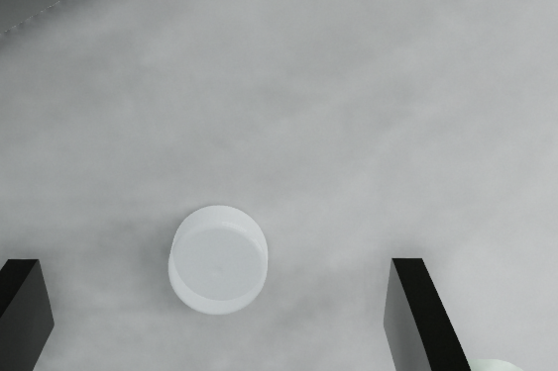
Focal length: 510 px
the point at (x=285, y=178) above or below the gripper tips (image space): Above.
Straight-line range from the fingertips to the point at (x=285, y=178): 2.8 cm.
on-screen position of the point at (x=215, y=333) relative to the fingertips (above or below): Below.
